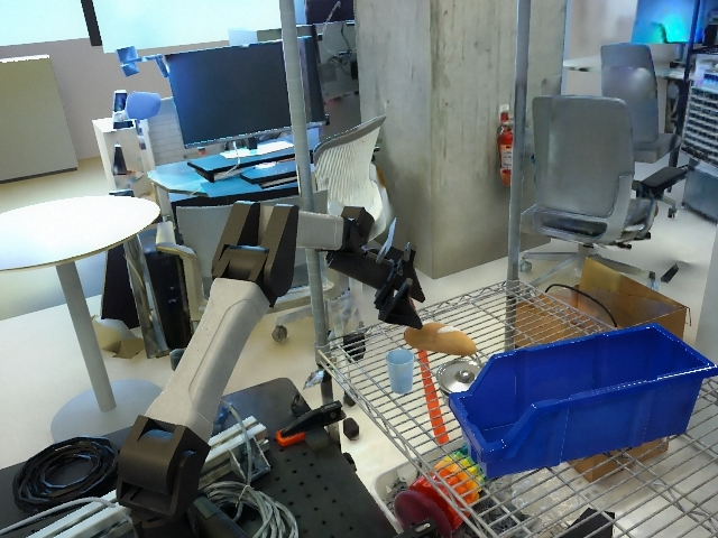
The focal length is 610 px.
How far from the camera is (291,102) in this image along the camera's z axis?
3.346ft

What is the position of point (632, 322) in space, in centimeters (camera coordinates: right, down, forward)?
(85.5, 16.7, 191.0)

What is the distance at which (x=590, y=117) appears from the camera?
228.2cm

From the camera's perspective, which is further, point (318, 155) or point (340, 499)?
point (318, 155)

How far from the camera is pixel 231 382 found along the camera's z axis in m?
2.377

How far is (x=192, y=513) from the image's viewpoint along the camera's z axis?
0.741 m

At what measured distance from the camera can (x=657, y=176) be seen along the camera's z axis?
2.449m

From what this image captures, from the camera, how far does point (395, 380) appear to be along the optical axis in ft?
3.469

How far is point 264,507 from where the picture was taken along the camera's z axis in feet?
2.524

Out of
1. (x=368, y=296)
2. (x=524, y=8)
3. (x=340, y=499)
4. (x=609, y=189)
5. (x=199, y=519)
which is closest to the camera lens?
(x=199, y=519)

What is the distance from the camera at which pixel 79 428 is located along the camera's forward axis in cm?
215.1

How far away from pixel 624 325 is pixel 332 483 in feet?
4.687

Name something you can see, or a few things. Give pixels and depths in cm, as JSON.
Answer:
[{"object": "blue plastic bin", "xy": [601, 377], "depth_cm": 98.1}, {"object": "bread loaf toy", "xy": [456, 345], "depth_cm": 114.1}, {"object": "office chair", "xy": [586, 196], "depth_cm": 241.0}, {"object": "light blue cup", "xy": [399, 371], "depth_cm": 104.4}]

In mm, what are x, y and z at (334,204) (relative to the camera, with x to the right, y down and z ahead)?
(-89, -238, 2252)

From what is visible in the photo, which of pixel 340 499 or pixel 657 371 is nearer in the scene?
pixel 340 499

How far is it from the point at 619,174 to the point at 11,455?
2397 mm

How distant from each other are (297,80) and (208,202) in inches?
74.28

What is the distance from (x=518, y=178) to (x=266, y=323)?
5.620 ft
